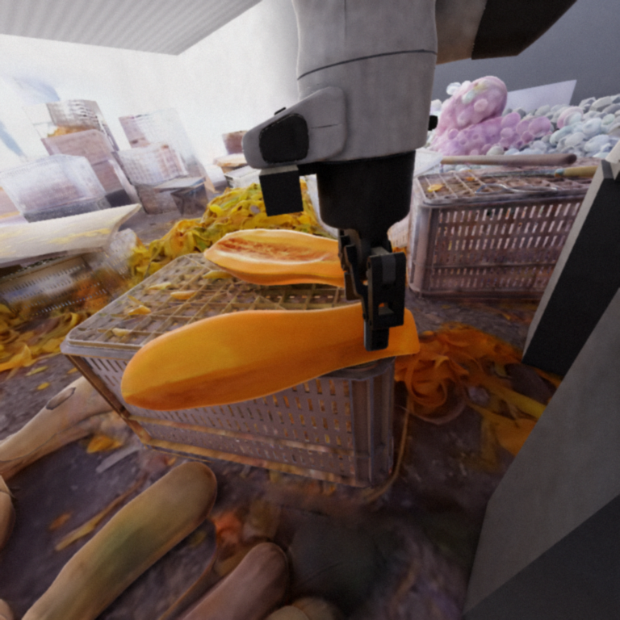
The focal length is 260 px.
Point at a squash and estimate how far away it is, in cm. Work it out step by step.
Location: (123, 547)
Endpoints: (102, 528), (142, 573)
Size in pixels = sqrt((142 - 102)**2 + (573 - 528)**2) = 60 px
Physical size ~ 8.3 cm
Depth = focal length * physical size / size in pixels = 260 * 8.3 / 60 = 36.0 cm
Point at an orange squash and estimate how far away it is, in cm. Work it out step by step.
Location: (326, 341)
Endpoints: (121, 382), (413, 317)
Size in pixels = sqrt((413 - 121)**2 + (382 - 317)**2) = 299 px
Physical size ~ 31.8 cm
Depth = focal length * physical size / size in pixels = 260 * 31.8 / 299 = 27.7 cm
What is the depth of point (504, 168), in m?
0.801
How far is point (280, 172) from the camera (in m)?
0.161
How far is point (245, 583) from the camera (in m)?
0.307
